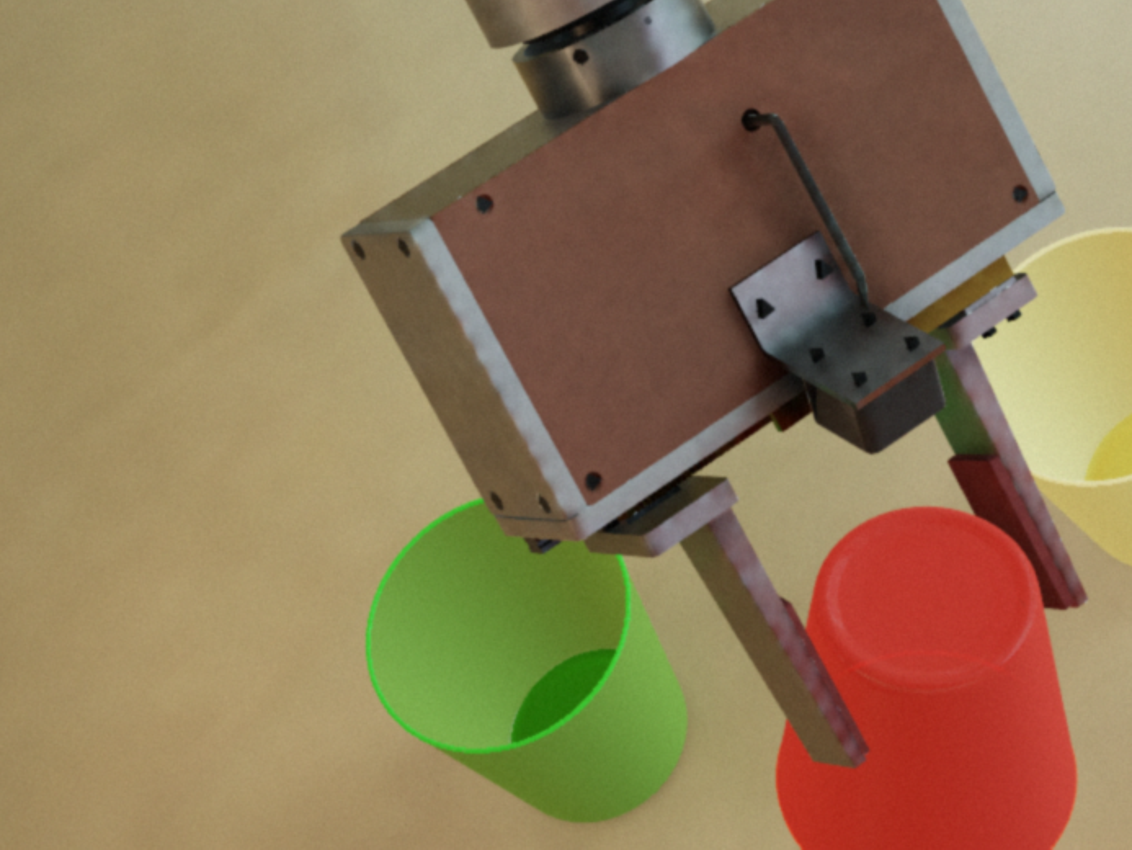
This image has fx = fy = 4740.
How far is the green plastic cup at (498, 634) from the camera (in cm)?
135.6
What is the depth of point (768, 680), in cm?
114.2
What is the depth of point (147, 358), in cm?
145.5
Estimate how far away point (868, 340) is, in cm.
109.8
